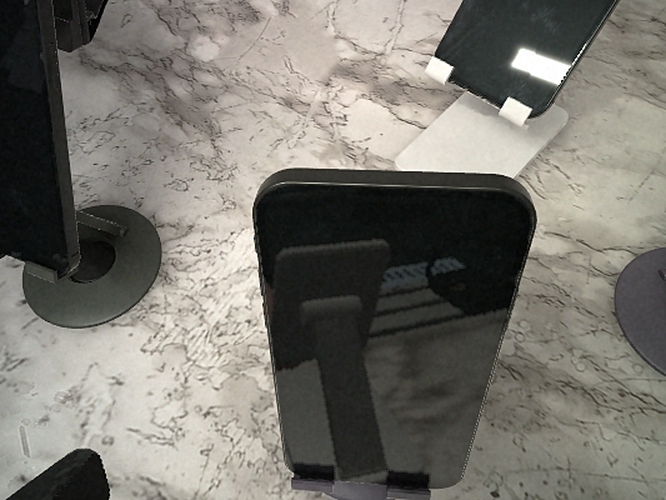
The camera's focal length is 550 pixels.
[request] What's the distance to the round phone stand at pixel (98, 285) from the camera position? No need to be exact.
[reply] 32cm
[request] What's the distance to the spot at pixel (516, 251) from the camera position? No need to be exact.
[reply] 14cm
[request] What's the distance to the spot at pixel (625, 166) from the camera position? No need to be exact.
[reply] 36cm
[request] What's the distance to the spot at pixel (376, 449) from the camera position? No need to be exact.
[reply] 21cm
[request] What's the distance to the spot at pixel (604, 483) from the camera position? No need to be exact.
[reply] 26cm
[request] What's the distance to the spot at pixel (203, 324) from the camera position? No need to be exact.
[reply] 31cm
